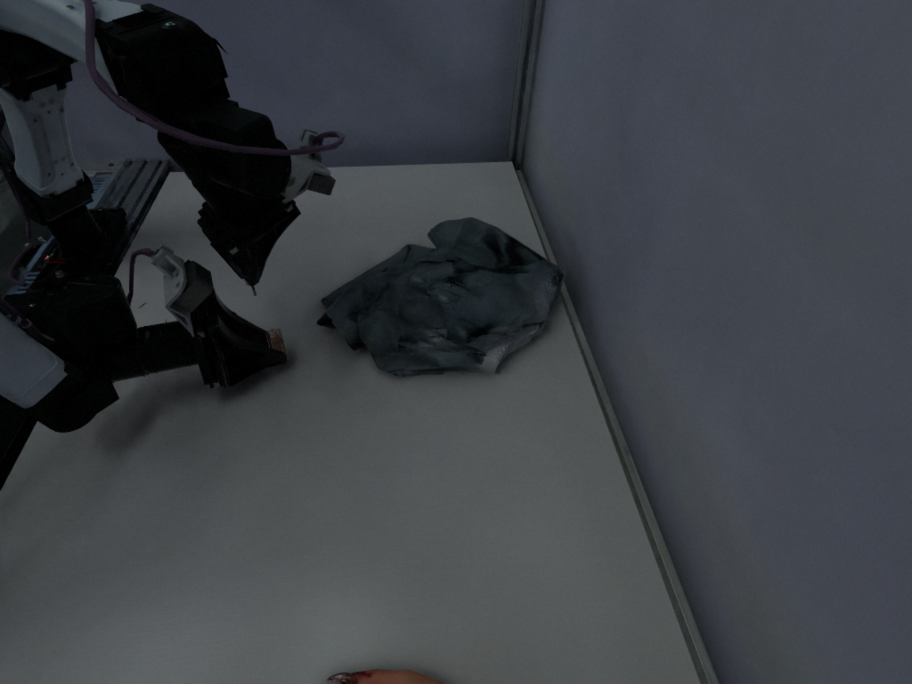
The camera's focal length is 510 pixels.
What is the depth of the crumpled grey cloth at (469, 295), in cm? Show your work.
Physical span ≈ 30.0 cm
Opposite edges: (373, 358), (536, 253)
Apparent span = √((536 − 373)² + (358 − 253)²) = 194 px
Depth = focal length × physical span / apparent span = 510 × 30.0 / 194 = 78.9 cm
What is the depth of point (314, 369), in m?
0.70
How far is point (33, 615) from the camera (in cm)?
48.3
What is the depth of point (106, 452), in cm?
60.1
